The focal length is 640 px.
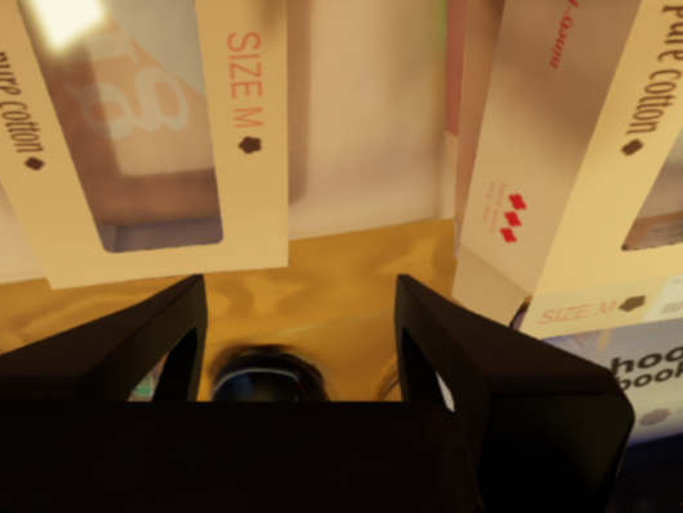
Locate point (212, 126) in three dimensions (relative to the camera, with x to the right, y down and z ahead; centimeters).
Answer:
(-4.2, -4.2, 20.5)

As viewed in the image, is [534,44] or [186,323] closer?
[186,323]

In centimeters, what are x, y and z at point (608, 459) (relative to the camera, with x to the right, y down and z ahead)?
(3.8, 2.9, 9.2)

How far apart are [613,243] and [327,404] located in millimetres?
155

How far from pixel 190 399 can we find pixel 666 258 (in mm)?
166

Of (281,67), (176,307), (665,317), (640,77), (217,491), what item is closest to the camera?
(217,491)

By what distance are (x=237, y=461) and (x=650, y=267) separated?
189mm

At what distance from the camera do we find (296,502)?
7.2 centimetres

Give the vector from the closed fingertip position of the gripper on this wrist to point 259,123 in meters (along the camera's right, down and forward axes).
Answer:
(-0.016, -0.054, 0.044)

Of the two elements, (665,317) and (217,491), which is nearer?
(217,491)

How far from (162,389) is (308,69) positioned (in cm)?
13.8

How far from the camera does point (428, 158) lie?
0.280 meters

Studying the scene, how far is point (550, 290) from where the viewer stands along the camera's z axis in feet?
0.735

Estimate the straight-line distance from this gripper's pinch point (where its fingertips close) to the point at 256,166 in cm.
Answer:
7.4

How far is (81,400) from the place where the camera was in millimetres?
86

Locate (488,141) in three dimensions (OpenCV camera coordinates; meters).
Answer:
(0.045, -0.035, 0.199)

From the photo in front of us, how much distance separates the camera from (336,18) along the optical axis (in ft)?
0.726

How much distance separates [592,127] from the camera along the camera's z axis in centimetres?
16.7

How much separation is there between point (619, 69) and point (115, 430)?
0.136 m

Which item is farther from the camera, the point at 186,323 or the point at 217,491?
the point at 186,323

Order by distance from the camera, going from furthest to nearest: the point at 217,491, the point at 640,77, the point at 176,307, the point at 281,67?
the point at 281,67 → the point at 640,77 → the point at 176,307 → the point at 217,491

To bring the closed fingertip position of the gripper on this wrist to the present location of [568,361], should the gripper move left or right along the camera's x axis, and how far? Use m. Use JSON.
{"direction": "right", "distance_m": 0.044}

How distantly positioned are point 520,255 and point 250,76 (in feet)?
0.349

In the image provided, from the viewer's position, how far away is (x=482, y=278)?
239 millimetres

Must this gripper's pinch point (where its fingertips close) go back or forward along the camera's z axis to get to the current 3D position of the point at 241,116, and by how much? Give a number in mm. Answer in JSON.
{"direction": "forward", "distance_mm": 40}

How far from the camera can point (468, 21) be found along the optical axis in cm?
20.0

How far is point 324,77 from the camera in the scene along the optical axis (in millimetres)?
239
